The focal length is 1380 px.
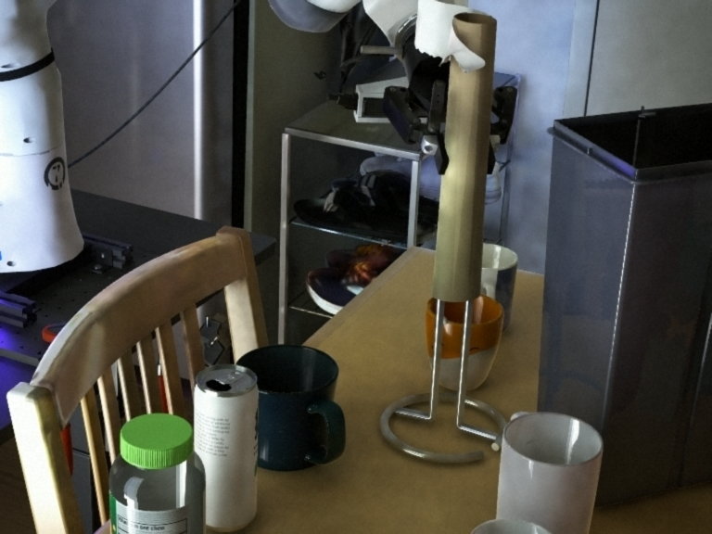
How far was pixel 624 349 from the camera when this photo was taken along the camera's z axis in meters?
1.253

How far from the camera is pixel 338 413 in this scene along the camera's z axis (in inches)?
52.42

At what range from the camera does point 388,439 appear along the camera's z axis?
4.661 ft

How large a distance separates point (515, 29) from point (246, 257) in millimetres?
1678

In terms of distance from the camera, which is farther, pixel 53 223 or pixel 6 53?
pixel 53 223

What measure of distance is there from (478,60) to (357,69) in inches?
76.72

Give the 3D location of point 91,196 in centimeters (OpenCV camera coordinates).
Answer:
(-38.4, -10.3, 199.4)

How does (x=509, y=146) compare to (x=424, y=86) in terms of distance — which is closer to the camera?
(x=424, y=86)

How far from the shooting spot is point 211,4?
2.526 metres

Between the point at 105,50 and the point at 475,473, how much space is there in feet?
5.014

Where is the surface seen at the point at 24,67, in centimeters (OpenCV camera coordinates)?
(-37.0, -22.3, 153.5)

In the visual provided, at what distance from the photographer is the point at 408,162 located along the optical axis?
3.018 m

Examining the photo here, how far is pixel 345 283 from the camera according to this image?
2.907 metres

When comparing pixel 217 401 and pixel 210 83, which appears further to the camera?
pixel 210 83

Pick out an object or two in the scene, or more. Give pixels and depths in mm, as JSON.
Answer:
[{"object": "cardboard tube", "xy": [443, 39], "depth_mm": 1333}, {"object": "can", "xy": [223, 450], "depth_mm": 1226}, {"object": "metal paper towel holder", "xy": [436, 367], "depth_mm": 1427}, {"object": "black shoe", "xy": [332, 212], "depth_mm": 2885}, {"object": "green lidded container", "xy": [143, 444], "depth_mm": 1108}, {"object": "chair", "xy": [99, 343], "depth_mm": 1432}]

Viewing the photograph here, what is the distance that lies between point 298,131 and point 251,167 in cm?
12.3

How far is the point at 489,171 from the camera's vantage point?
1.340 m

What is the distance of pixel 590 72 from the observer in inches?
123.08
